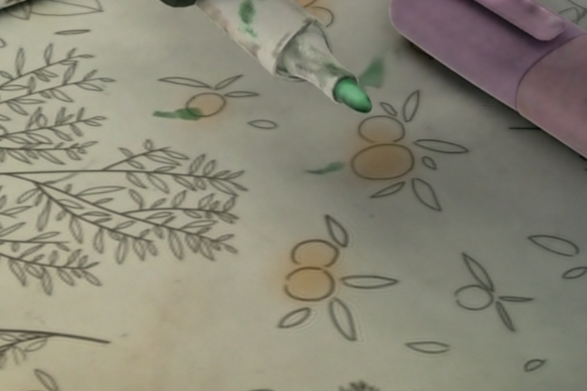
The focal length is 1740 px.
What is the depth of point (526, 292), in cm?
32.9
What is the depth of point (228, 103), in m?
0.378
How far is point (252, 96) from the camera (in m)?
0.379
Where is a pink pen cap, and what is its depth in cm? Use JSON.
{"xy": [474, 4], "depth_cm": 37.1}
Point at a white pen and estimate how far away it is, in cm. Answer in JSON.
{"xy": [308, 58], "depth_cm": 30.0}
